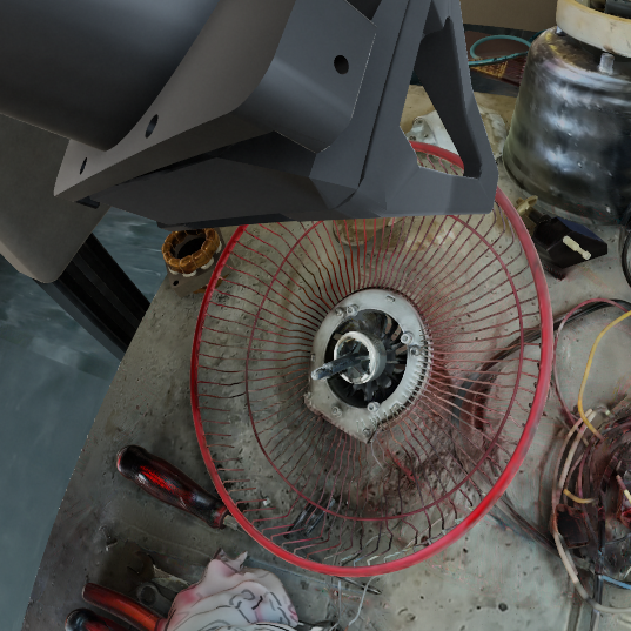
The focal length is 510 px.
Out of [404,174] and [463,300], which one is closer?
[404,174]

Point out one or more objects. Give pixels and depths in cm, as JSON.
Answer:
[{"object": "red handled pliers", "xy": [101, 597], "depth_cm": 33.1}, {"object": "grey mixer jar", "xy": [623, 85], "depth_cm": 32.3}, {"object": "red wire fan guard", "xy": [351, 377], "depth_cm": 33.6}]

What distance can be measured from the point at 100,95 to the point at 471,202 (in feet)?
0.309

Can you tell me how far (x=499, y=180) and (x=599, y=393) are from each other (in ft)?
0.792

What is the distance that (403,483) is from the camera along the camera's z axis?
1.130ft

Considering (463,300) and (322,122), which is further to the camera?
(463,300)

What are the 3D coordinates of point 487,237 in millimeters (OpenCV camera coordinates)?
(155, -72, 440)

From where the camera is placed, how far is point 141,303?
86.3cm

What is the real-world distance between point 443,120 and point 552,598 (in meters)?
0.309

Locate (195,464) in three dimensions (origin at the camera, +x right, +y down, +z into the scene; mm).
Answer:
(-99, 118, 391)

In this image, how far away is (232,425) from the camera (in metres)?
0.402

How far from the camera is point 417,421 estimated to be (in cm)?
36.6

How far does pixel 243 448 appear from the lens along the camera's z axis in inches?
15.31

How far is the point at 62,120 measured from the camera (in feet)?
0.251

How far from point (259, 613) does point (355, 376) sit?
0.177 meters

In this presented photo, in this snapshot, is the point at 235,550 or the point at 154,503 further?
the point at 154,503

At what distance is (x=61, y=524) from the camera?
39.1 centimetres

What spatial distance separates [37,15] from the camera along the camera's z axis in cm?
5.7
